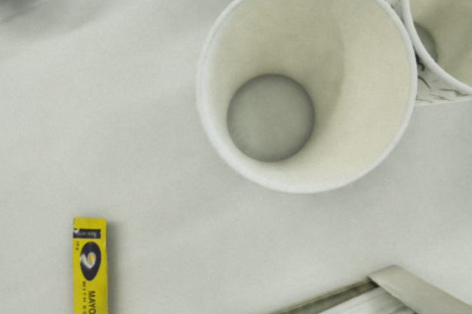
the paper cup at (324, 109) depth value: 23.2 centimeters
the yellow condiment packet depth value: 26.1 centimeters
distance from the paper cup at (324, 109) to the yellow condiment packet at (95, 256): 18.5 centimeters
the paper cup at (324, 109) breadth: 8.9 centimeters
